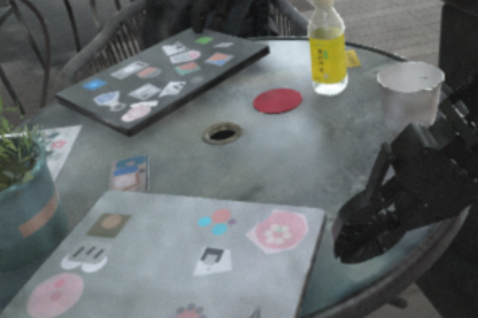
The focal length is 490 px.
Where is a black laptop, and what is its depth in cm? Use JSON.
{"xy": [149, 90], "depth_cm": 88.7}
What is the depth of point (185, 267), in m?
0.531
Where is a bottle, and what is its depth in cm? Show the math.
Location: (321, 57)
Opposite edges: (325, 8), (329, 96)
Apparent size = √((329 - 325)² + (96 - 8)²) = 88 px
Real size ≈ 14.9 cm
Depth = focal length · real size / apparent size = 490 · 14.9 / 88 = 83.0 cm
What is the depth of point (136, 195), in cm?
64.4
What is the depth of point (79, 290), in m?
0.520
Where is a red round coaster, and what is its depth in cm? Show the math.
Location: (278, 97)
Opposite edges: (253, 101), (301, 101)
Apparent size = 301 - 253 = 48 px
Real size ≈ 8.6 cm
Depth = focal length · real size / apparent size = 490 · 8.6 / 48 = 87.8 cm
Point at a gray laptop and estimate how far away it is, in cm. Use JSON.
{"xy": [147, 303], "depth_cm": 49.7}
